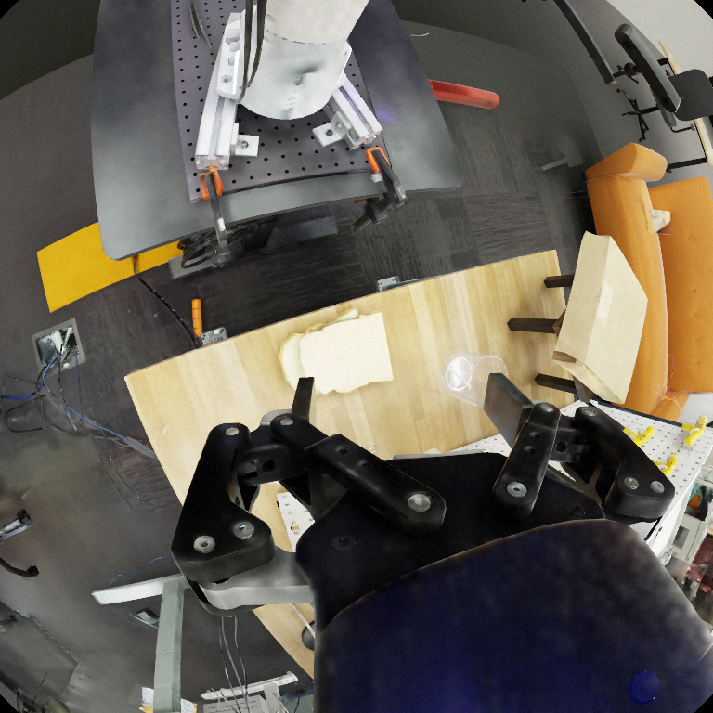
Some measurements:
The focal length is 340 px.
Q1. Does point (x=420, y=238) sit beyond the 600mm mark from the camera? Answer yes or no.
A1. yes

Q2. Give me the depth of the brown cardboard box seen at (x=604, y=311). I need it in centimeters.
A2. About 45.8cm.

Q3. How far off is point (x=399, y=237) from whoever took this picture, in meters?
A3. I'd say 1.340m.

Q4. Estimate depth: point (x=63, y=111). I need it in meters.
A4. 0.756m or so.

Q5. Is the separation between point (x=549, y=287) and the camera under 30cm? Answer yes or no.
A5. no

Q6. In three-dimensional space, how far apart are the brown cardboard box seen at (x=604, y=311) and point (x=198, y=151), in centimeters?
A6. 65.1cm

